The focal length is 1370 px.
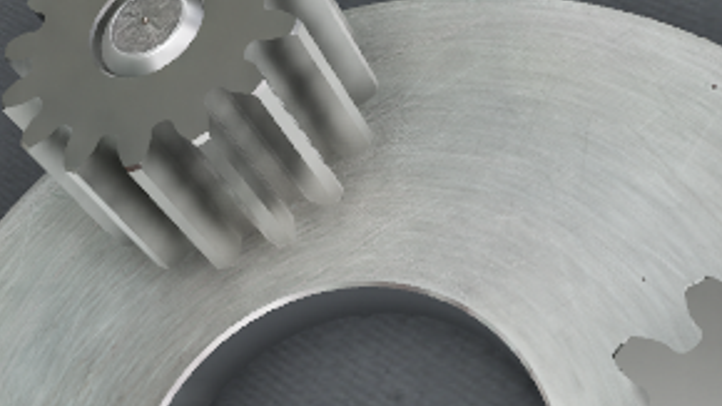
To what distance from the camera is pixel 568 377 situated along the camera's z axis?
151mm

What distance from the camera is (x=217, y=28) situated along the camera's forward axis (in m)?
0.16

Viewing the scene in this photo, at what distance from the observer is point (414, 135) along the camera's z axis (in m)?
0.17

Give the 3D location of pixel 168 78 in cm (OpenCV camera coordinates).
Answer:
(-2.2, -1.5, 15.9)

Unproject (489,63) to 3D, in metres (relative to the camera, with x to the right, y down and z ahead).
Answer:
(0.016, -0.018, 0.176)

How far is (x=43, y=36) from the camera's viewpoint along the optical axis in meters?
0.17

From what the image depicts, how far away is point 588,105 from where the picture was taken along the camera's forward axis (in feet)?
0.55

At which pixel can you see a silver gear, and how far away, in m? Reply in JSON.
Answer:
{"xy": [207, 128], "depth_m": 0.153}

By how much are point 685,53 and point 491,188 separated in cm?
2.7

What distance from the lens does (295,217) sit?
0.17 m

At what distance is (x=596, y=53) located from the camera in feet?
0.56

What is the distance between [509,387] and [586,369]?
1.3cm

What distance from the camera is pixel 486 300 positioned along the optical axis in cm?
15.9

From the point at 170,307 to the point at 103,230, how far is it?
0.70 inches
